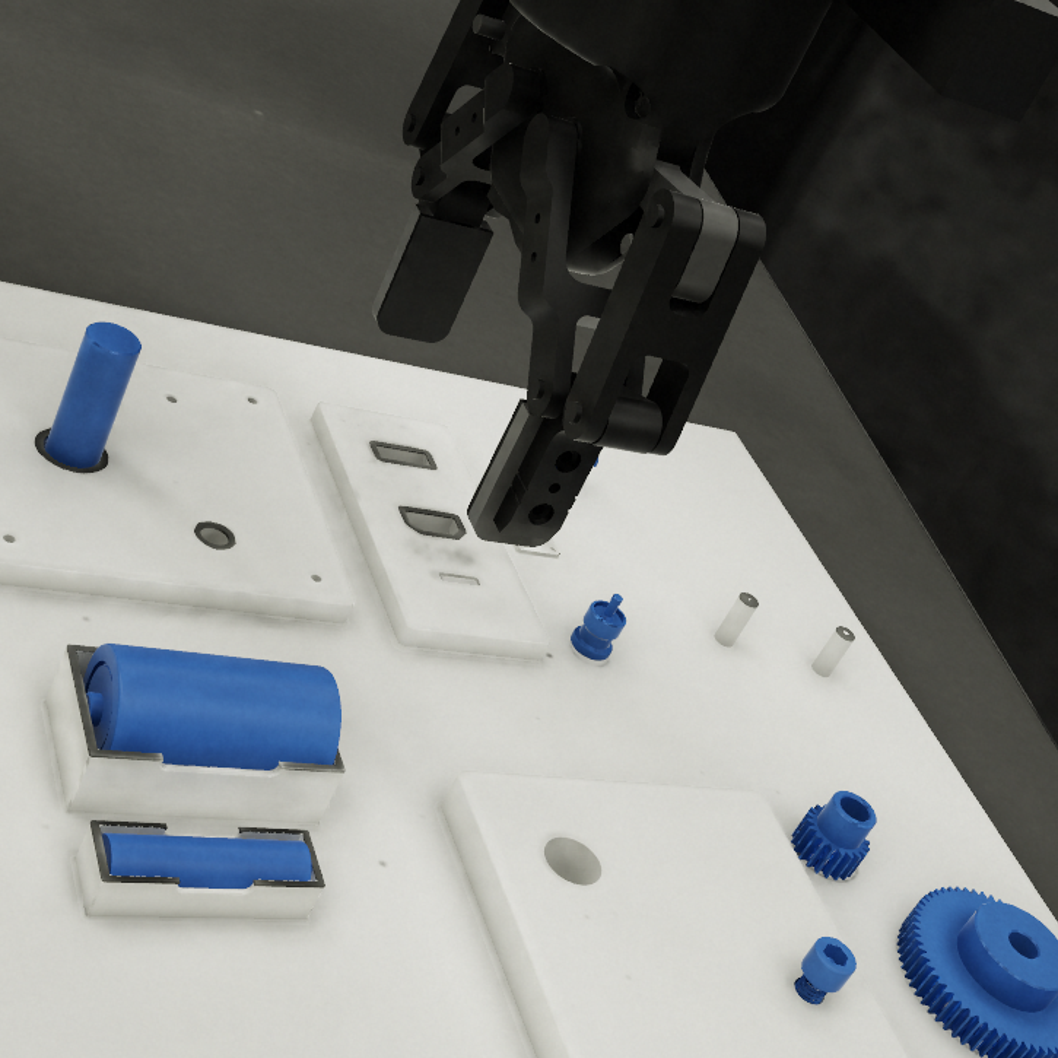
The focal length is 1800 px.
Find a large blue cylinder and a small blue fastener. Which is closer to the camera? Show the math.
Large blue cylinder: at (155, 683), depth ~ 43.2 cm
Small blue fastener: at (832, 962), depth ~ 48.0 cm
Compare the depths: 43.2 < 48.0
Answer: large blue cylinder
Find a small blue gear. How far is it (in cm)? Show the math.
Pixel: (839, 836)
Endpoints: (813, 866), (862, 798)
Size in the image = sqrt((862 - 813)**2 + (866 - 798)**2) = 84 px
Actual size ~ 2.6 cm
Depth = focal length * actual size / size in the image = 1800 * 2.6 / 84 = 55.7 cm
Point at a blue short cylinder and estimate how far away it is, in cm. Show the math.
Pixel: (98, 365)
Endpoints: (66, 465), (118, 325)
Size in the image = sqrt((118 - 66)**2 + (465 - 325)**2) = 149 px
Actual size ~ 4.4 cm
Depth = focal length * actual size / size in the image = 1800 * 4.4 / 149 = 53.2 cm
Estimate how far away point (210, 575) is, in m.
0.514
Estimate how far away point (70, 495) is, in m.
0.514
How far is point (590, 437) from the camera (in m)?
0.396
